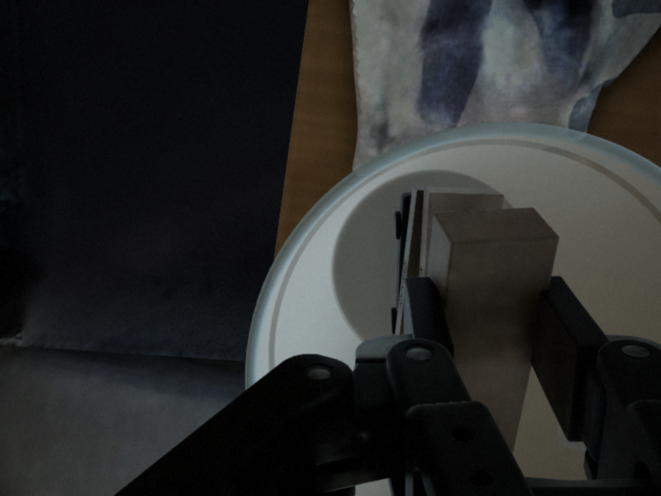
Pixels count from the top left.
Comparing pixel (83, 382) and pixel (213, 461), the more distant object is pixel (83, 382).
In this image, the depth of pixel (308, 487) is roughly 4.7 in.
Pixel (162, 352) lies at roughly 33.5 in from the camera.
